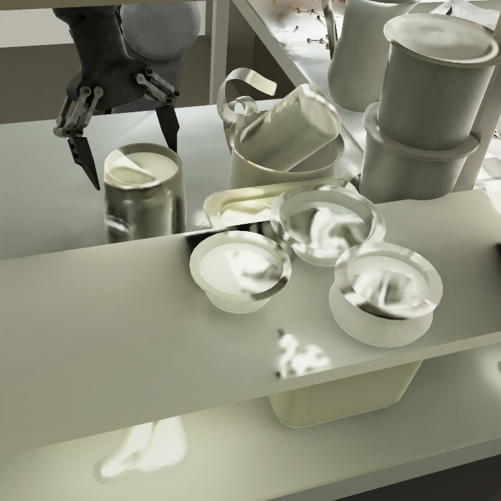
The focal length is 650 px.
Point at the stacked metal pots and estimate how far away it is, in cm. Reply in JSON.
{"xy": [421, 75], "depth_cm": 60.4}
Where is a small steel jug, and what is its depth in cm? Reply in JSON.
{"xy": [288, 118], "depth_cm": 72.6}
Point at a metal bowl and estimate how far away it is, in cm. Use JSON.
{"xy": [306, 213], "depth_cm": 61.6}
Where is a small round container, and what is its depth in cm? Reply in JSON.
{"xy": [248, 258], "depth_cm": 56.1}
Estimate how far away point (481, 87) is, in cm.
61.6
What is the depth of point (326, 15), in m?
1.10
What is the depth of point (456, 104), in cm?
61.7
